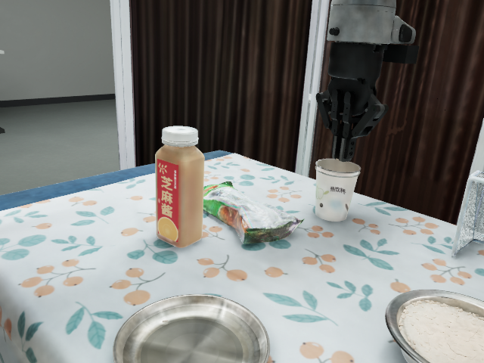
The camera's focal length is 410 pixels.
Operator: will need to grip the brown drink bottle seen at (181, 198), how wide is it
A) 0.123 m
B) 0.063 m
Robot: B) 0.063 m
Operator: If you measured the brown drink bottle seen at (181, 198) with a tape, what would you get along its longest side?
A) 0.135 m
B) 0.298 m
C) 0.201 m
Robot: A) 0.135 m
